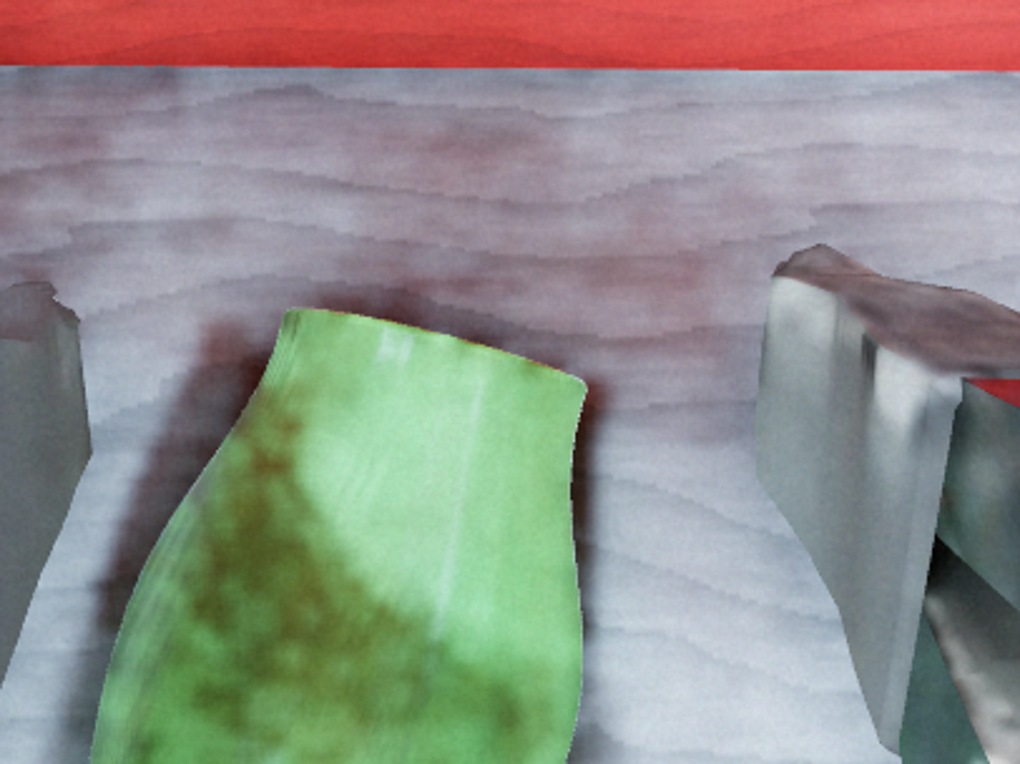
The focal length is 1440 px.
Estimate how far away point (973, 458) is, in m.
0.067
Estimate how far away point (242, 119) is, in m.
0.129
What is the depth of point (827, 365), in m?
0.087
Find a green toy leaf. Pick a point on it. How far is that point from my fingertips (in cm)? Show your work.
Where the fingertips would meet: pixel (419, 330), depth ≈ 10.0 cm
Green toy leaf: pixel (380, 654), depth ≈ 9.6 cm
Ahead = object depth − fingertip depth = 9.6 − 10.0 = -0.4 cm
Right of the fingertips ≈ -0.2 cm
Down from the fingertips ≈ 2.1 cm
Distance = √(ahead² + right² + down²) = √((-0.4)² + (-0.2)² + 2.1²) = 2.1 cm
